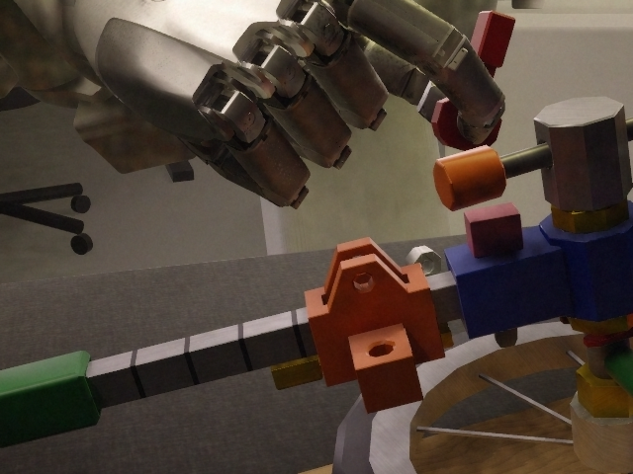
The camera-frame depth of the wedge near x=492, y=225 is fifteen inches.
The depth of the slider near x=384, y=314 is fifteen inches.
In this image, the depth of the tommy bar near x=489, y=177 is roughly fourteen inches.
